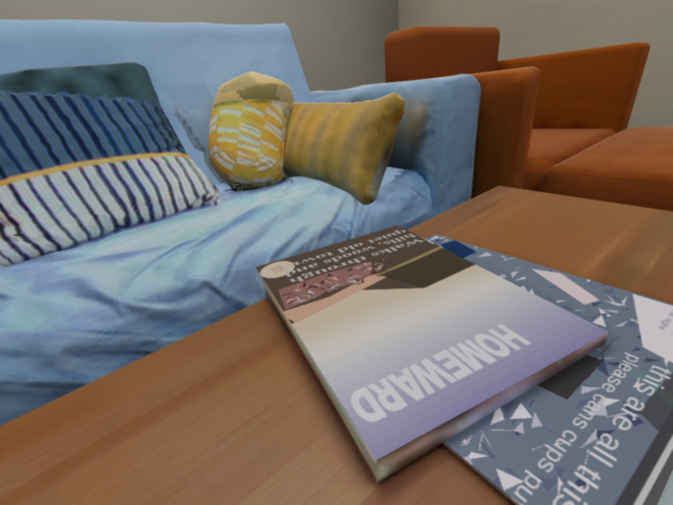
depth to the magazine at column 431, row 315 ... 28 cm
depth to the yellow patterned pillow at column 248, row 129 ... 91 cm
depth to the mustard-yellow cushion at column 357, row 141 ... 67 cm
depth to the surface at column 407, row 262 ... 36 cm
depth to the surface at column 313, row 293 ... 33 cm
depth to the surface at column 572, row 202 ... 51 cm
